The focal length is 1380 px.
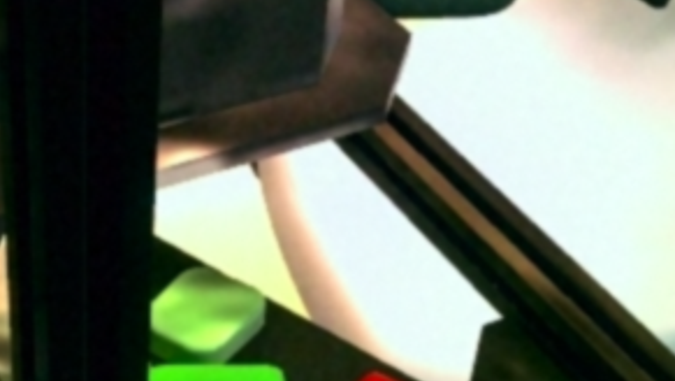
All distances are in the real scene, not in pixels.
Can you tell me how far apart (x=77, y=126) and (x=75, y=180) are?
0.034 ft

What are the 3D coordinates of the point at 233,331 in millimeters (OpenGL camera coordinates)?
(-46, -62, -609)

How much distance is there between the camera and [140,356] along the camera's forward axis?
0.25 meters

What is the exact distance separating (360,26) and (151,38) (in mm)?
292

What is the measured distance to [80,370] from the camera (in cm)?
24.2

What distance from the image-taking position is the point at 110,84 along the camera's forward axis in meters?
0.21

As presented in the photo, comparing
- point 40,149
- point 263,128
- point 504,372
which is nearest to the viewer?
point 40,149

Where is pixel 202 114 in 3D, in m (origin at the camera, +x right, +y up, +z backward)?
(-0.043, 0.024, -0.441)

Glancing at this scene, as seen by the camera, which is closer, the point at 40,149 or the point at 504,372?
the point at 40,149

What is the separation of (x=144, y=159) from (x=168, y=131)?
0.702 feet

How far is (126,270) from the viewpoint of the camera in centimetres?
23.4

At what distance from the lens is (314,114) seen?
44.8 cm

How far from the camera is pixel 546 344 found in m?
0.41

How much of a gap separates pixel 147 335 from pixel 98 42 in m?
0.06

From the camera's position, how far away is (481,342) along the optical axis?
1.343 ft

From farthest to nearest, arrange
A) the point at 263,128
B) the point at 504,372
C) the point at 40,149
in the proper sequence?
the point at 263,128 > the point at 504,372 > the point at 40,149

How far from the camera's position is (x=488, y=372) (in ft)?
1.31

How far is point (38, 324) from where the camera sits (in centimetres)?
23.6

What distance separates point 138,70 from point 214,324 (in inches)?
16.12

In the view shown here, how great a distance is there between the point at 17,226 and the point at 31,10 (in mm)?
49

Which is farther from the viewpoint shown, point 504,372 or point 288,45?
point 288,45

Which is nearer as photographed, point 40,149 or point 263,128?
point 40,149

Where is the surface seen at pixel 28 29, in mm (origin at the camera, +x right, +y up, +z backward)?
(-45, 24, -199)
